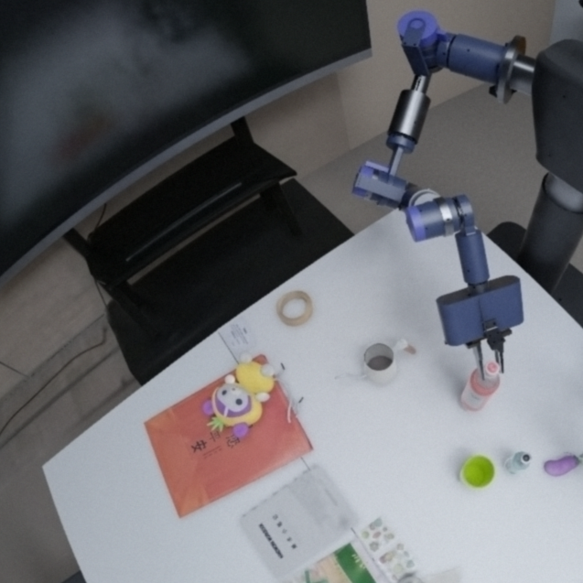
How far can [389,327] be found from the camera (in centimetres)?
110.1

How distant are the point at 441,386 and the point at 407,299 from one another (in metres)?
0.260

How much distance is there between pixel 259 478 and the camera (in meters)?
0.966

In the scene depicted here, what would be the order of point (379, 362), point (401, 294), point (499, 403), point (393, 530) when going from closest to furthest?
point (393, 530) → point (499, 403) → point (379, 362) → point (401, 294)

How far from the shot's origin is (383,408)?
39.12 inches

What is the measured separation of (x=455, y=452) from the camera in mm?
895

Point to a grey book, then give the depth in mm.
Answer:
(279, 528), 885 mm

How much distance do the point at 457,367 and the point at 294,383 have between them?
417mm

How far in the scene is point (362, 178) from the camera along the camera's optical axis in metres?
0.941

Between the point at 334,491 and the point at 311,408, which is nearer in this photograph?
the point at 334,491

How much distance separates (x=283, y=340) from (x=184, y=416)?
33.8 cm

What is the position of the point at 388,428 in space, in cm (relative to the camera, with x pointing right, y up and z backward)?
(23.1, -32.4, -96.5)

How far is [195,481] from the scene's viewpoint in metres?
0.991

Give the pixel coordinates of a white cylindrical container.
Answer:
(379,360)

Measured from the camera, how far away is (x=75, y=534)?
997 millimetres

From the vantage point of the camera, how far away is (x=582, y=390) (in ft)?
2.900

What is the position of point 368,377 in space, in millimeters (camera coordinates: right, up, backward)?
(188, -209, -1024)

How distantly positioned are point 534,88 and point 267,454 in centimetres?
102.8

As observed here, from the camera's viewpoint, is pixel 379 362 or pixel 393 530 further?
pixel 379 362
